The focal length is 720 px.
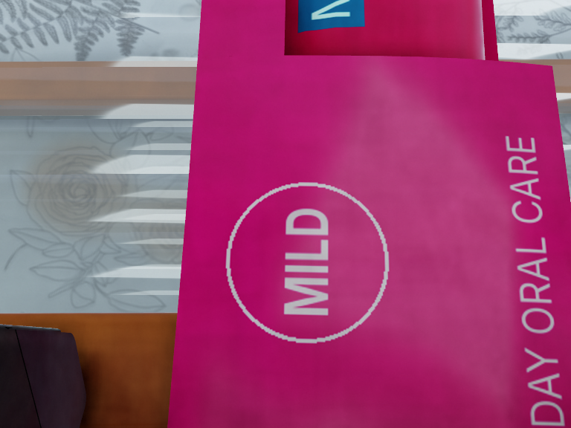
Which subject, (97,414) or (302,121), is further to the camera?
(97,414)

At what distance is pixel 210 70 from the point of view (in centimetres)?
7.1

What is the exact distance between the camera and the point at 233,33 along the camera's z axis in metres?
0.072

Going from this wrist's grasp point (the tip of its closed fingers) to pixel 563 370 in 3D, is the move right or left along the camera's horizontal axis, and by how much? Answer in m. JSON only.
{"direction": "right", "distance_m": 0.018}

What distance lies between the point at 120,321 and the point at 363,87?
0.048m

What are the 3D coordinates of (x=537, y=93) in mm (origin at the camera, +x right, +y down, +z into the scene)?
(25, -12, 71)

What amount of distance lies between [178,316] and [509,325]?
0.029 meters

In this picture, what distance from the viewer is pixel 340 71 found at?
0.070 meters

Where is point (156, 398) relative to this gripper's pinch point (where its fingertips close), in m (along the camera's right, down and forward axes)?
(-0.022, 0.012, 0.007)

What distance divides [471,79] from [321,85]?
1.5 cm

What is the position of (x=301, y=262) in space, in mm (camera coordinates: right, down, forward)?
(1, 4, 64)

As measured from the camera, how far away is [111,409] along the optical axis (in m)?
0.093

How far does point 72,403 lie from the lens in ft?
0.282

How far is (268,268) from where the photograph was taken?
6.4 centimetres

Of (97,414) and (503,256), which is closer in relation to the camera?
(503,256)

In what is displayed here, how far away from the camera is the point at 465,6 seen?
0.085 meters

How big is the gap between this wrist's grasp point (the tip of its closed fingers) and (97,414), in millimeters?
33

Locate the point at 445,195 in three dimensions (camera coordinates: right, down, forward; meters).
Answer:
(0.015, -0.002, 0.066)

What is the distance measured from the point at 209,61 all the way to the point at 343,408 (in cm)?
3.6

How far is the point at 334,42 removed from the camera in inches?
3.10

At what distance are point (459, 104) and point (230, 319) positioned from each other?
0.098 feet

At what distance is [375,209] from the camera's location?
6.6cm

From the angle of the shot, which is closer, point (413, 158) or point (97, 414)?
point (413, 158)
